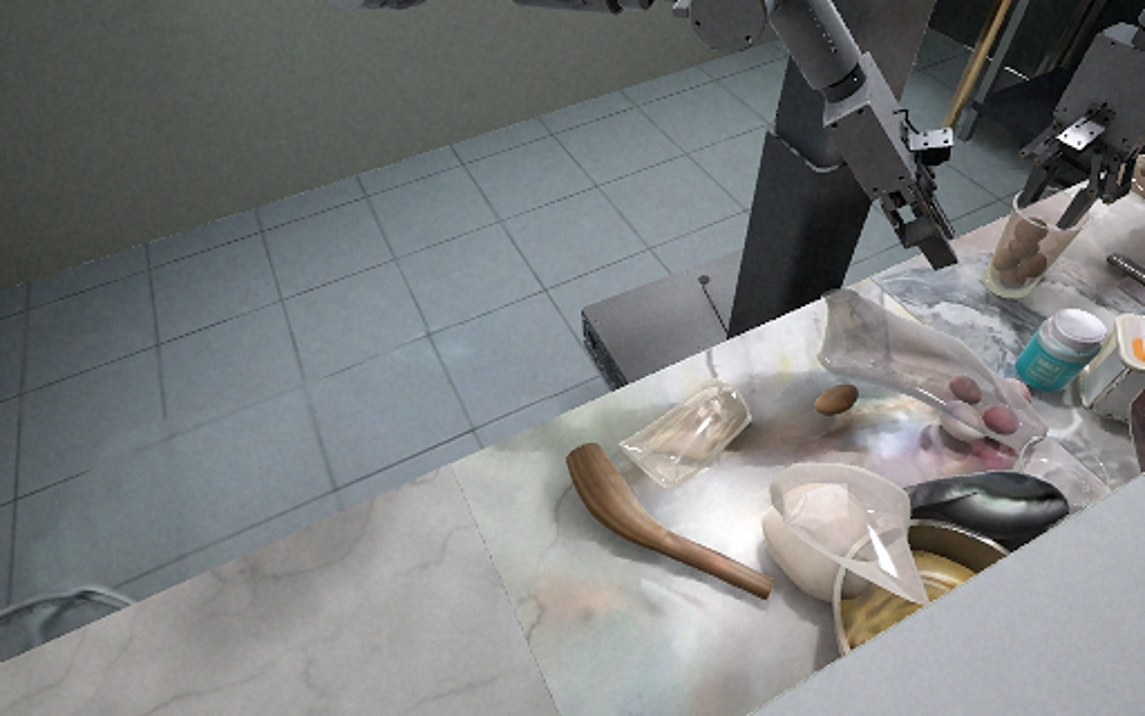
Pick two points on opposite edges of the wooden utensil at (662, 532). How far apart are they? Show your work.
Real size ≈ 21.3 cm
Edge pixels: (566, 457), (727, 583)
Size in the image = √((727 - 566)² + (583 - 457)²) = 204 px
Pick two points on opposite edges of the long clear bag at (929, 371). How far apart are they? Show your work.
Real size ≈ 7.8 cm
Edge pixels: (916, 398), (949, 335)
Size in the image = √((949 - 916)² + (398 - 335)²) = 71 px
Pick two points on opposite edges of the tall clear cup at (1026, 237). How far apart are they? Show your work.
Real size ≈ 7.7 cm
Edge pixels: (1006, 219), (1053, 261)
Size in the image = √((1053 - 1006)² + (261 - 219)²) = 63 px
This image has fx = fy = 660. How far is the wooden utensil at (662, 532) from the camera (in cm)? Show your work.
Depth = focal length · real size / size in the image = 660 · 21.3 / 204 = 68.9 cm
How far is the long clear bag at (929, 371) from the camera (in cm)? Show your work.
Depth = focal length · real size / size in the image = 660 · 7.8 / 71 = 72.5 cm
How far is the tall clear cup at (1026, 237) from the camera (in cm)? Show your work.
Depth = focal length · real size / size in the image = 660 · 7.7 / 63 = 80.7 cm
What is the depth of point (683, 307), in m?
1.586
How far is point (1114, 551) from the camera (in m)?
0.367
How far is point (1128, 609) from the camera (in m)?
0.348
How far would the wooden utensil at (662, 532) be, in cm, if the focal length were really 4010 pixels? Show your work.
Depth = focal length · real size / size in the image = 4010 · 21.3 / 204 = 418.7 cm
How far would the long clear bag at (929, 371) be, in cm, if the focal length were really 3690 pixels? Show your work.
Depth = focal length · real size / size in the image = 3690 · 7.8 / 71 = 405.4 cm
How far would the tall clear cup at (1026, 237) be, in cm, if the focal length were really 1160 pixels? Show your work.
Depth = focal length · real size / size in the image = 1160 · 7.7 / 63 = 141.8 cm
